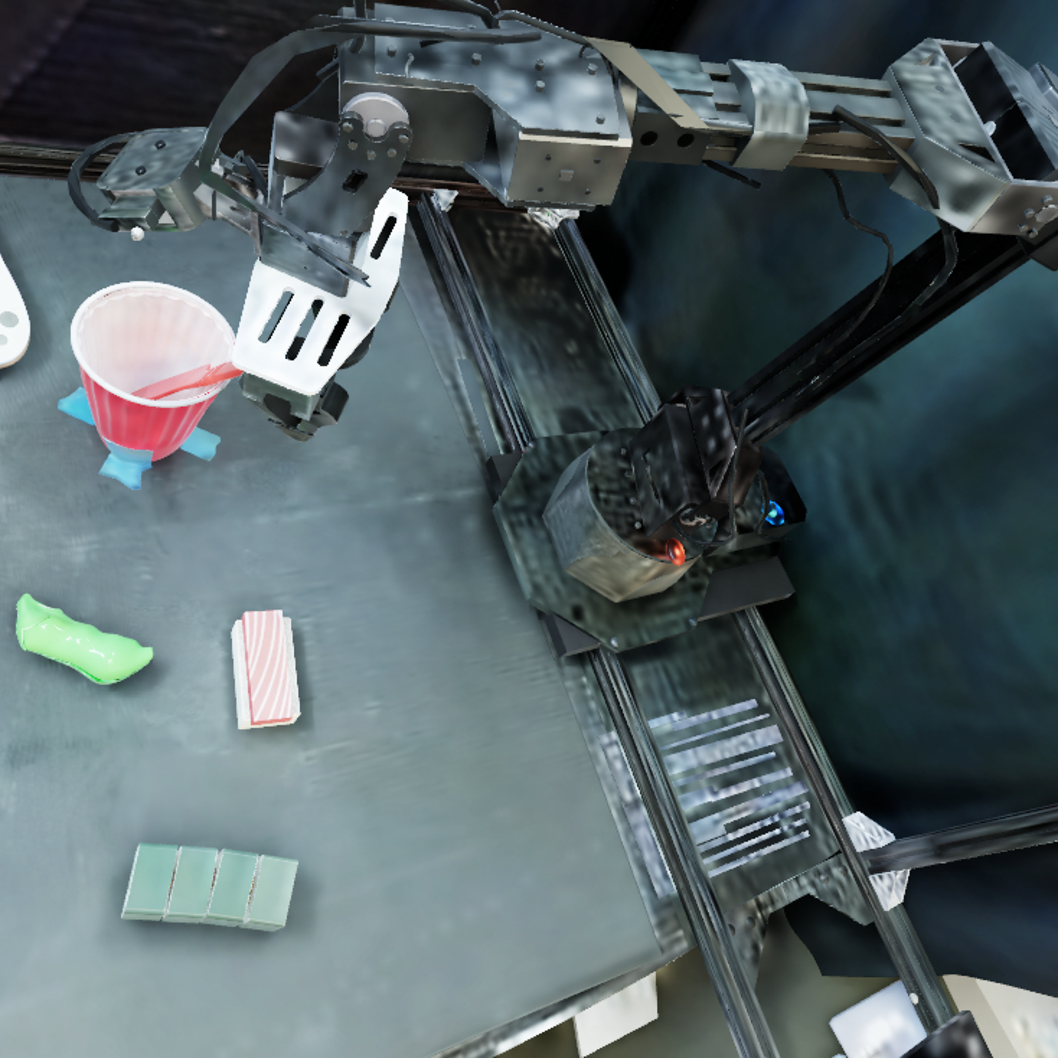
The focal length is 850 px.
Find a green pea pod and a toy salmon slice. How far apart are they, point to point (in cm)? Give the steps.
Green pea pod: pixel (42, 630), depth: about 51.8 cm
Toy salmon slice: pixel (274, 692), depth: about 56.1 cm
Difference in the image plane: about 13.8 cm
Depth difference = 56.1 - 51.8 = 4.3 cm
Distance = sqrt(difference in the image plane^2 + depth difference^2) = sqrt(13.8^2 + 4.3^2) = 14.5 cm
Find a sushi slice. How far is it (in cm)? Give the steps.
Position in the image: (239, 864)
Edges: (221, 925), (238, 850)
Apparent span = sqrt((238 - 221)^2 + (925 - 850)^2) = 77 px
Physical span: about 4.4 cm
Distance = focal length * physical span / apparent span = 850 * 4.4 / 77 = 48.6 cm
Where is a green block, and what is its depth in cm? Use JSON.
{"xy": [154, 867], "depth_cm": 48.1}
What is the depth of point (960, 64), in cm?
41.8
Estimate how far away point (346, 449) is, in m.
0.716
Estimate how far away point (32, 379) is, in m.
0.629
